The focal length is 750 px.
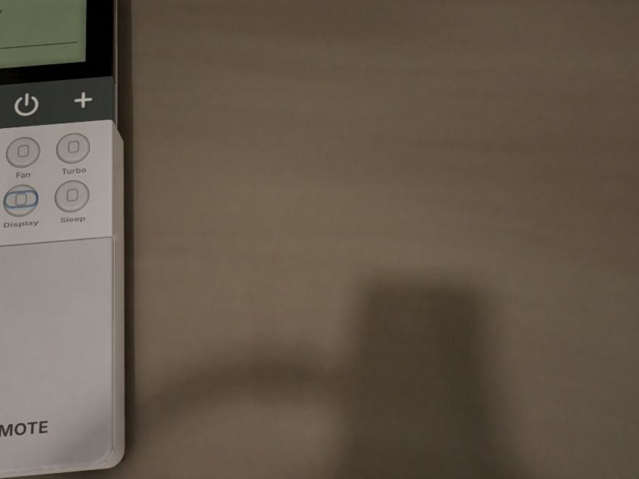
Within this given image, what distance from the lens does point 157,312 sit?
0.750 ft

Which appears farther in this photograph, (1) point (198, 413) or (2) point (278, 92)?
(2) point (278, 92)

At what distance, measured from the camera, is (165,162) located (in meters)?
0.246

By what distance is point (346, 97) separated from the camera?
0.255 m

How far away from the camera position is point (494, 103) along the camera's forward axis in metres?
0.254

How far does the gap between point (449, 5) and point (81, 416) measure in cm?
18.4

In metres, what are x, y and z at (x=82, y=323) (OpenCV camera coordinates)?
(-0.066, 0.024, 0.208)

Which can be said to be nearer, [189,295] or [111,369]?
[111,369]

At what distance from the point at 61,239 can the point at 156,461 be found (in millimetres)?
70

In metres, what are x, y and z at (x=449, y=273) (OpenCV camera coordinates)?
(0.040, 0.011, 0.234)

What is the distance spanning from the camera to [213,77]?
0.844 ft

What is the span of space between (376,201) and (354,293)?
31 millimetres

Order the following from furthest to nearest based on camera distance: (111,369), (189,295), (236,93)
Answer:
(236,93) → (189,295) → (111,369)

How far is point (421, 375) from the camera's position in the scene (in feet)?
0.731

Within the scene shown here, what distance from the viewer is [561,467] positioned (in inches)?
8.43

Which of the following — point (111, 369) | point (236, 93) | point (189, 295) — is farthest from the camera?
point (236, 93)

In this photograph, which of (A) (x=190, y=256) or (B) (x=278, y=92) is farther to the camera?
(B) (x=278, y=92)

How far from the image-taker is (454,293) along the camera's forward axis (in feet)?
0.759

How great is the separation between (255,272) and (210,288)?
0.048ft

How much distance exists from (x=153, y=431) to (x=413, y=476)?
0.249ft

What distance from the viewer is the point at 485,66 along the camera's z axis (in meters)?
0.259

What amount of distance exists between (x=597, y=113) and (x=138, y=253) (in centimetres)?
15.8

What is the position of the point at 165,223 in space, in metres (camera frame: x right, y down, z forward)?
(-0.049, -0.005, 0.239)
